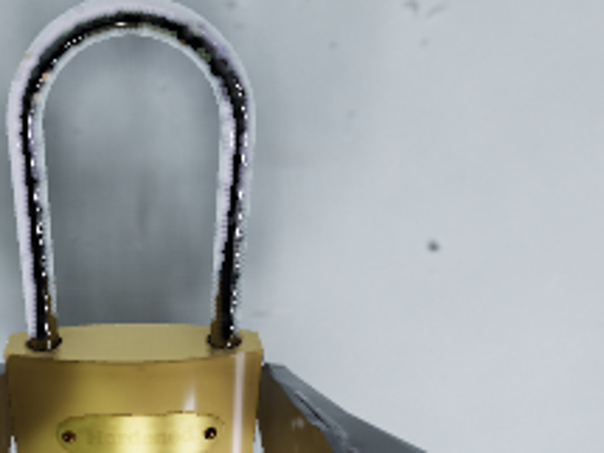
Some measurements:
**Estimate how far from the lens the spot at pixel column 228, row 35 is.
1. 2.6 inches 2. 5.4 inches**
2

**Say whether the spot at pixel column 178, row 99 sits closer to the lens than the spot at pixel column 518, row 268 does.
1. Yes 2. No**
1

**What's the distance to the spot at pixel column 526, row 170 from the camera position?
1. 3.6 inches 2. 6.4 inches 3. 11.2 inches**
2

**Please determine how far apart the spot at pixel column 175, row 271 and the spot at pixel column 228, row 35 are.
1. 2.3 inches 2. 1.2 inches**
1

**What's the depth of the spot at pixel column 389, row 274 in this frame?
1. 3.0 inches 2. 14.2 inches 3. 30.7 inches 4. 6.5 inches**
4

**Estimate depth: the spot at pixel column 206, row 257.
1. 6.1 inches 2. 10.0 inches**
1

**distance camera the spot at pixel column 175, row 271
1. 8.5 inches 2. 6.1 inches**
2

